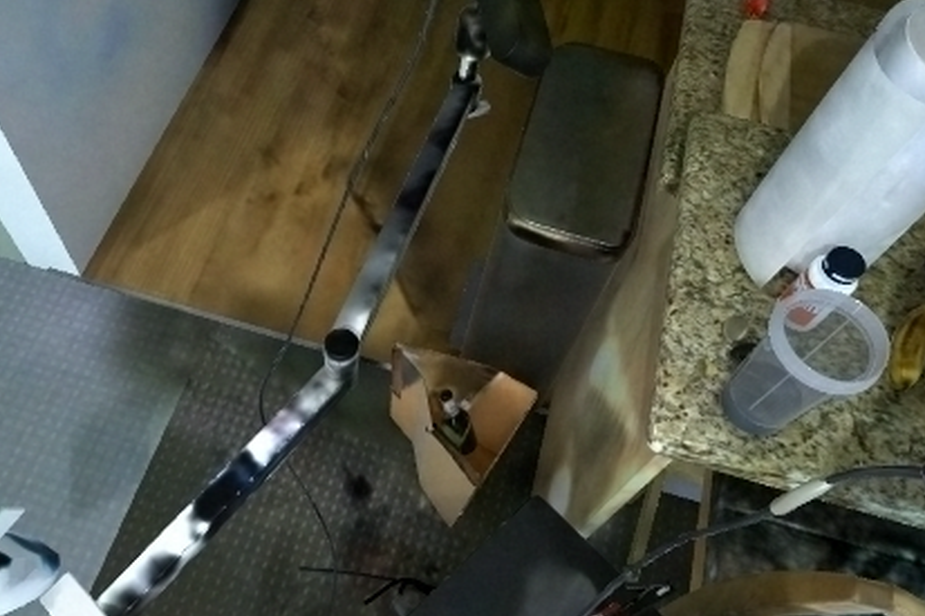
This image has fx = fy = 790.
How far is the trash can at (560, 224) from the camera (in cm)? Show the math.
Real size: about 22.2 cm
Opposite edges: (502, 204), (629, 249)
Apparent size = sqrt((629 - 502)^2 + (249 - 204)^2) = 135 px
Depth = focal length * real size / apparent size = 790 * 22.2 / 135 = 129.9 cm
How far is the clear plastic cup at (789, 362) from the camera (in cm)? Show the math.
Real size: about 16.7 cm
Opposite edges: (721, 396), (879, 318)
Apparent size = sqrt((879 - 721)^2 + (396 - 318)^2) = 176 px
Depth = focal length * real size / apparent size = 790 * 16.7 / 176 = 75.0 cm
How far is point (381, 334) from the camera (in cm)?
195.7
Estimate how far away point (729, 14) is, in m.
1.310
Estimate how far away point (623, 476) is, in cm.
100.4
